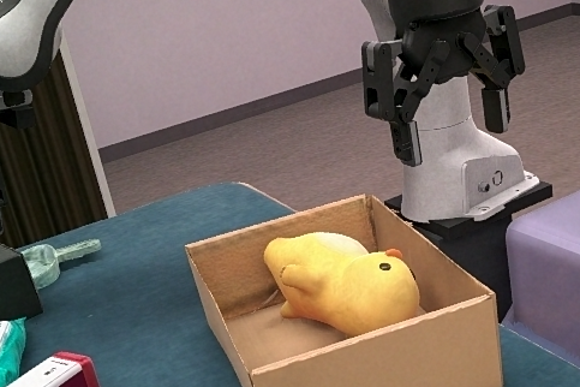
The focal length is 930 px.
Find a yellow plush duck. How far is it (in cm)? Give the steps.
Location: (304, 267)
Edge pixels: (329, 324), (352, 239)
Size in the image = √((352 − 329)² + (324 − 239)²) = 88 px
True size ≈ 10.8 cm
Distance = focal length × true size / size in the image = 930 × 10.8 / 88 = 114.1 cm
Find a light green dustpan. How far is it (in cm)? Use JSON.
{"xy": [48, 272], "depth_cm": 143.0}
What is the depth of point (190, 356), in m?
1.154
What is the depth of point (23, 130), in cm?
228.1
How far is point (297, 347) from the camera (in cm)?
112.3
